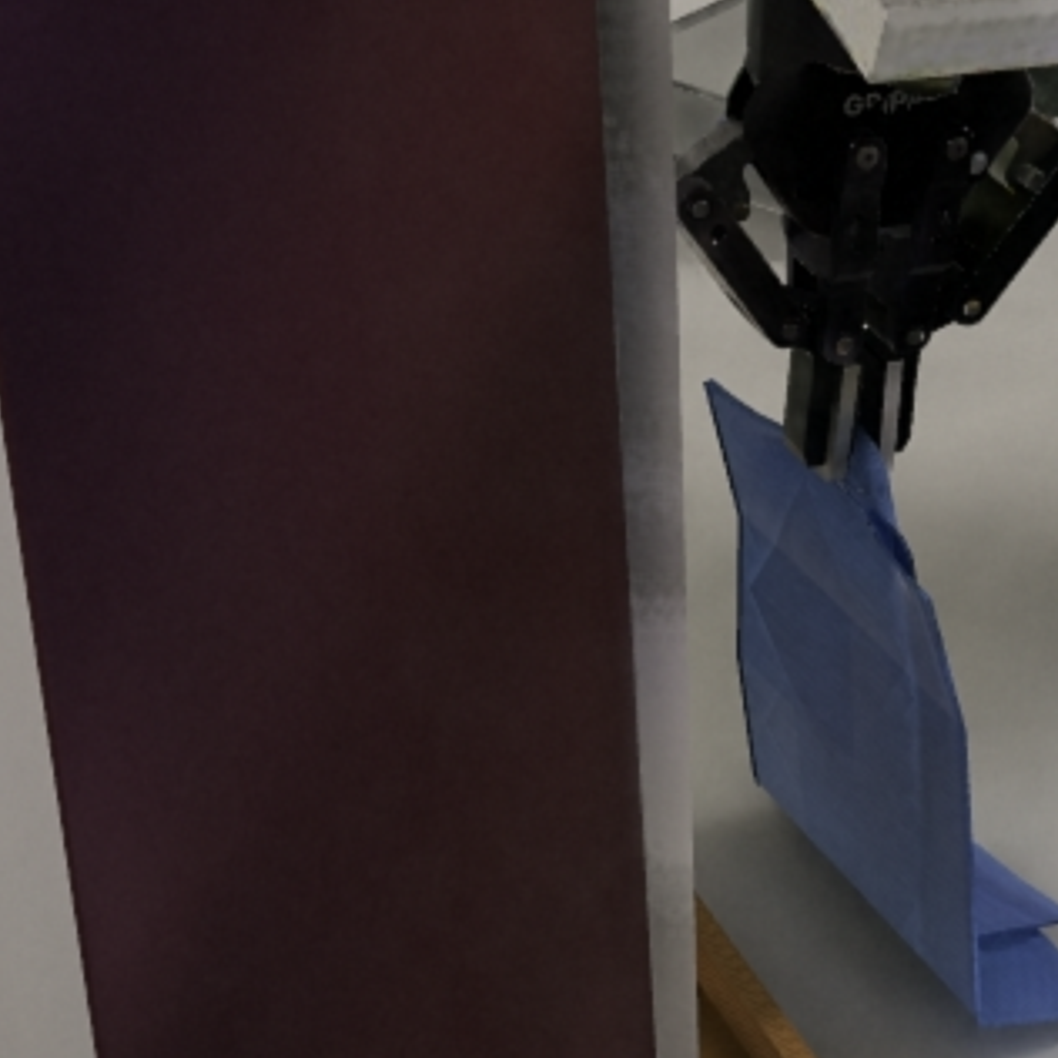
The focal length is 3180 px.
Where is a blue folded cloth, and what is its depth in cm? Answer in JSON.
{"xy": [858, 768], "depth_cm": 92.6}
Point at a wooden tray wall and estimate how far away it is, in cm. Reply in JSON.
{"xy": [734, 999], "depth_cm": 89.7}
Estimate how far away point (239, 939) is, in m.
0.38
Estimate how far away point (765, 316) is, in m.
0.83
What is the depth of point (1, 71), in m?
0.31
